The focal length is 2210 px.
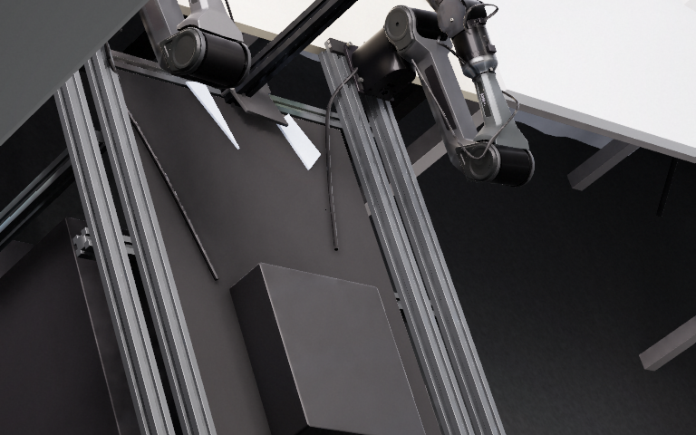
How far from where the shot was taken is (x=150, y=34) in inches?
118.08

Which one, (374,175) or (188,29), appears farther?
(374,175)

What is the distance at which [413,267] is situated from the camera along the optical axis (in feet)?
11.040

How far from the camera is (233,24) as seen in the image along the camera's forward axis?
116.02 inches

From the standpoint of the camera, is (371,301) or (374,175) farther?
(374,175)

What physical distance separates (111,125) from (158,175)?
0.101 meters

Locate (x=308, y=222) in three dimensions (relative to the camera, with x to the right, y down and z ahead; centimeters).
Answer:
(-5.9, 0.7, 329.7)

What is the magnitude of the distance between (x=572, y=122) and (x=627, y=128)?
10.8 cm

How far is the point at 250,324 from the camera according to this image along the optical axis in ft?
9.944

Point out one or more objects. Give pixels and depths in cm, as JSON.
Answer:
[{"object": "thin dark rods", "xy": [336, 247], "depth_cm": 329.7}, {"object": "dark box", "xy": [306, 345], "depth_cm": 300.7}]

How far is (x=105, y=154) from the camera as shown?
429.0 centimetres

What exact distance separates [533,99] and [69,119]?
1153 millimetres

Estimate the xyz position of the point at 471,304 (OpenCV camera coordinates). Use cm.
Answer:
(27.3, 19.3, 487.2)

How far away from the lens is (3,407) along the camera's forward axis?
328.7cm

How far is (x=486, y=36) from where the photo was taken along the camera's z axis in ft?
11.192

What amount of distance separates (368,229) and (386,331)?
0.927 ft

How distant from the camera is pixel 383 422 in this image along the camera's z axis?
302.5 cm

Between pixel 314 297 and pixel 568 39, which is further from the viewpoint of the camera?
pixel 568 39
